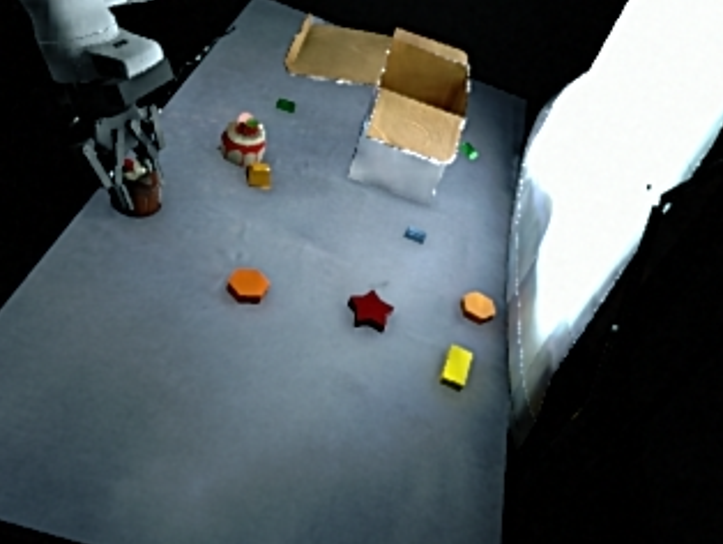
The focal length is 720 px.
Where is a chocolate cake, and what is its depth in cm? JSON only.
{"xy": [143, 199], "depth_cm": 92.3}
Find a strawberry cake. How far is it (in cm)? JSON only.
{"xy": [245, 132], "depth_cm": 108.2}
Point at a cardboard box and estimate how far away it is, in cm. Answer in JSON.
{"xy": [429, 123], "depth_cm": 103.9}
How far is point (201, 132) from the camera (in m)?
1.110
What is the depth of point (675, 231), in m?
0.776
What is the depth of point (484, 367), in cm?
96.0
